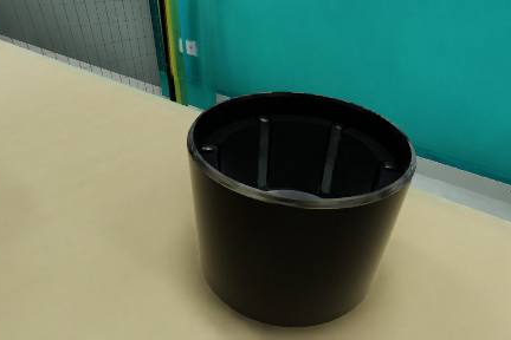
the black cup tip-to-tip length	8.7 cm
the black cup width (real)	5.8 cm
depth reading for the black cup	14.4 cm
